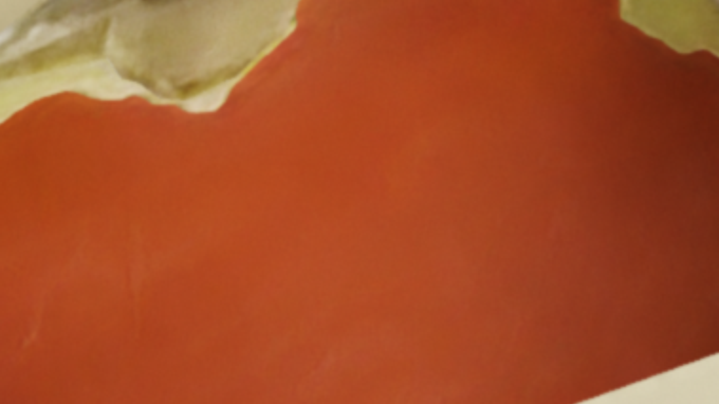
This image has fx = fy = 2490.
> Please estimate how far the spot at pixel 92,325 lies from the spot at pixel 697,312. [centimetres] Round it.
9 centimetres.
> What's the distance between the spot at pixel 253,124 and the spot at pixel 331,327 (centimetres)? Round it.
4 centimetres.
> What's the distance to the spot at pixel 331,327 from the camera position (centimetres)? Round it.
34 centimetres.
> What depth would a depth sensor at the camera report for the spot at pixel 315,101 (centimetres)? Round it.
37 centimetres.
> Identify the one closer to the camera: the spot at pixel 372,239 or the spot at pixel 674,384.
The spot at pixel 674,384.
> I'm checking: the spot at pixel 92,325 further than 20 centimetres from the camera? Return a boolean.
True
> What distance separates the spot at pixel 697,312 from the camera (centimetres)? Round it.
32 centimetres.
